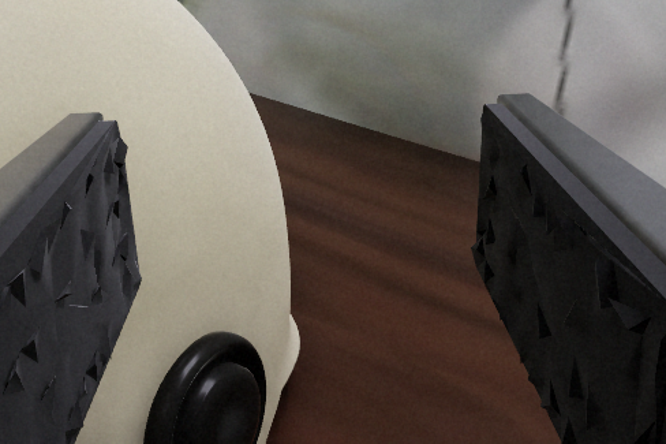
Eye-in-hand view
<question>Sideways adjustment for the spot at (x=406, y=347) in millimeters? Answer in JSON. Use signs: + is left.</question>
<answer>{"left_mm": -38}</answer>
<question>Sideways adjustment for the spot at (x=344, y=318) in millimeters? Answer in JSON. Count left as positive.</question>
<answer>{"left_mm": -16}</answer>
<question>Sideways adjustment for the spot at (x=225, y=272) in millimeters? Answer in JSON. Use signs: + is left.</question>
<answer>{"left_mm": 19}</answer>
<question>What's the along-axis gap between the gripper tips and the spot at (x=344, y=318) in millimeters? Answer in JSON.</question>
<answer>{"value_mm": 168}</answer>
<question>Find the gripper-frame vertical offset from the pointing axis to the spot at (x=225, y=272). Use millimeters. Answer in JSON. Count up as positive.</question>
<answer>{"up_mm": -47}</answer>
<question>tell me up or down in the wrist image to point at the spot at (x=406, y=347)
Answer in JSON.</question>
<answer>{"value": "down"}</answer>
